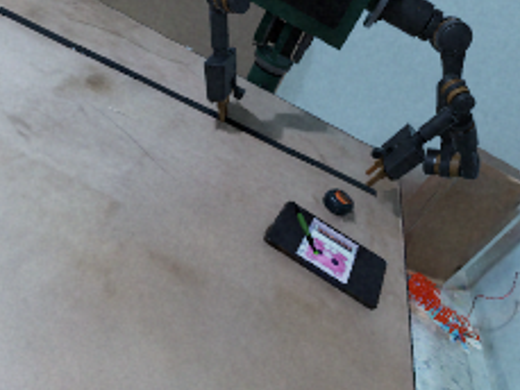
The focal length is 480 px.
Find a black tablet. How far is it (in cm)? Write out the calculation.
Position in the image: (355, 270)
Edges: (275, 219), (381, 287)
Apparent size = √((381 − 275)² + (287 − 219)²) = 126 px
Actual size ≈ 25.8 cm
Distance from the camera = focal length × actual size ÷ apparent size = 480 × 25.8 ÷ 126 = 98.3 cm
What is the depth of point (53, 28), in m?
1.195
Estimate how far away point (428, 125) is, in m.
1.136
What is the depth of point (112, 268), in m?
0.743
